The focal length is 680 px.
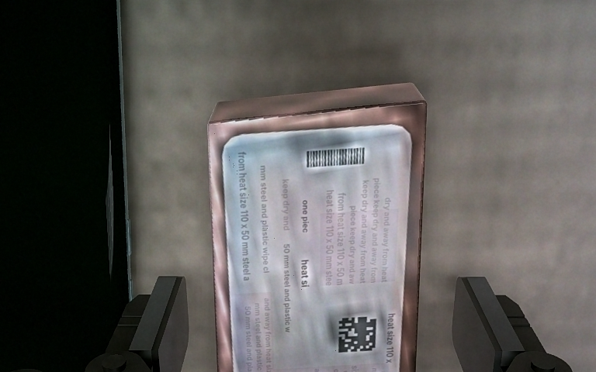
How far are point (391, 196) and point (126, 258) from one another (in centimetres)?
7.6

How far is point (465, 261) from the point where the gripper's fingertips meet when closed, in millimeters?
45

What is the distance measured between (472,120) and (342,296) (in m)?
0.059

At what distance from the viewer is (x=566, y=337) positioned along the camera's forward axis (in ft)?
0.687

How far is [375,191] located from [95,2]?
0.081m

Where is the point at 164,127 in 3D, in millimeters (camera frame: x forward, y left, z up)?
(184, 36, 16)

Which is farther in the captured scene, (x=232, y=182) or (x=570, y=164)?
(x=570, y=164)

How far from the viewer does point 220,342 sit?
7.22 inches

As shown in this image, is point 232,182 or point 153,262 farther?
point 153,262

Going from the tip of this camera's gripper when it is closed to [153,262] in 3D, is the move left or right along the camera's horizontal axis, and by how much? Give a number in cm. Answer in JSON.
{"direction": "left", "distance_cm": 4.9}

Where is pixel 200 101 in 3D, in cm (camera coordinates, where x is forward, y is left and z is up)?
(18.1, 2.6, 2.3)

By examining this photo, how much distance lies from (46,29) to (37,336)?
0.292 ft

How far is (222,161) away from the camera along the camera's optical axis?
164mm

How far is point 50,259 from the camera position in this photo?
0.187 metres

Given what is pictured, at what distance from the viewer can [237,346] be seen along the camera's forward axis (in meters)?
0.184

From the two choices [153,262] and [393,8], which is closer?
[393,8]

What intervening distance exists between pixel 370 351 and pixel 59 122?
102 mm

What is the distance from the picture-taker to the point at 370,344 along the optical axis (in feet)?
0.603

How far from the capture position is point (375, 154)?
0.537 ft

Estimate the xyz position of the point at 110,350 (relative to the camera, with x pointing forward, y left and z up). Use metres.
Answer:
(0.157, 0.043, -0.038)

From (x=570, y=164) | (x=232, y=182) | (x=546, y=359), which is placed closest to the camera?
(x=546, y=359)

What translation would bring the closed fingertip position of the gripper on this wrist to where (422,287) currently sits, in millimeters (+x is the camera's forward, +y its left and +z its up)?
(12, -31, 2)

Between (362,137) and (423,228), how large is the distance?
0.151 ft

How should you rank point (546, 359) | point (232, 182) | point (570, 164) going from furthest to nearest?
point (570, 164) → point (232, 182) → point (546, 359)

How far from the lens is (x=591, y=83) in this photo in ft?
0.590

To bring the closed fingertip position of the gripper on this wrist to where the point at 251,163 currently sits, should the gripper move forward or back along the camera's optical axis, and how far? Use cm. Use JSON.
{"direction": "back", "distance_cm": 2.6}

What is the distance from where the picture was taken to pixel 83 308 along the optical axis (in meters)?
0.193
